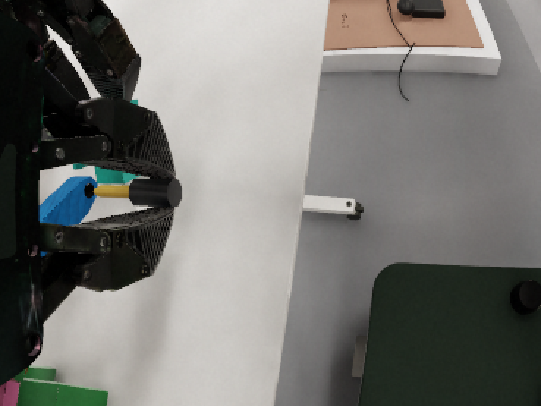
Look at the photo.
estimated depth of the pin at (150, 195) (centimetres):
19.0
farther from lens, the white box at (442, 60) or the spot at pixel (62, 340):
white box at (442, 60)
the spot at pixel (321, 35) distance to camera (centimetres):
32.5
camera-to-spot at pixel (166, 268) distance (centimetres):
24.6
